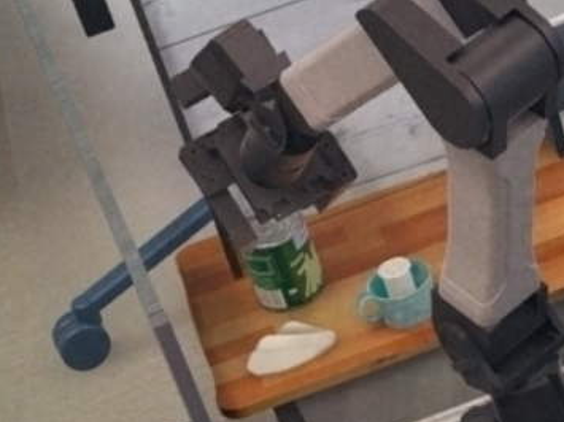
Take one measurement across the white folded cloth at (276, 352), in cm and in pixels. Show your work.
Physical span ~ 7.7 cm
Edge pixels: (248, 367), (324, 329)
Span in the image = sqrt((324 - 248)**2 + (367 - 329)**2) = 85 px
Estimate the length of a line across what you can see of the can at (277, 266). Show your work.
Physical span ~ 6.5 cm
Edge pixels: (249, 277), (316, 253)
Span in the image = sqrt((316 - 249)**2 + (277 - 253)**2) = 71 px
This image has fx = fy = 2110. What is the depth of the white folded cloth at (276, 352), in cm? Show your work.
Distance from the camera = focal length * physical span / span in the image = 2110 * 7.7 / 85 = 191.1 cm
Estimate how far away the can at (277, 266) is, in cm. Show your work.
Distance from the camera = focal length * physical span / span in the image = 2110 * 6.5 / 71 = 193.2 cm
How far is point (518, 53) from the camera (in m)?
1.44
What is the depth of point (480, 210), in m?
1.53
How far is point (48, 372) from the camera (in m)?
2.95
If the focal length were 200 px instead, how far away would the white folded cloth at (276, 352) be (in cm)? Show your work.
Distance from the camera = focal length * physical span / span in the image = 200 * 7.7 / 85 = 18.1 cm
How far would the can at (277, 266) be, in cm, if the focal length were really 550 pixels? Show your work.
Distance from the camera = focal length * physical span / span in the image = 550 * 6.5 / 71 = 50.4 cm
